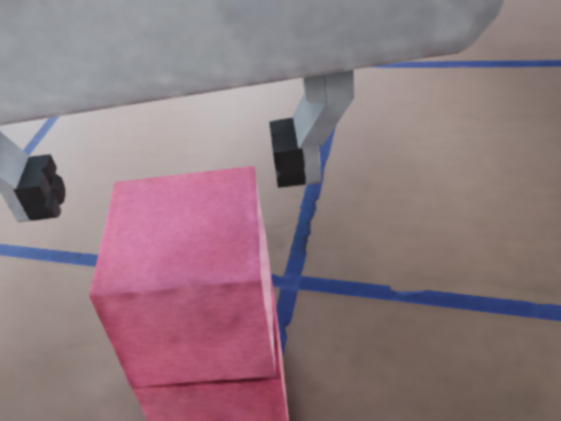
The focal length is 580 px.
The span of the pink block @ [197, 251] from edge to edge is 6.4 centimetres.
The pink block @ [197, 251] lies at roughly 19.9 centimetres from the camera.
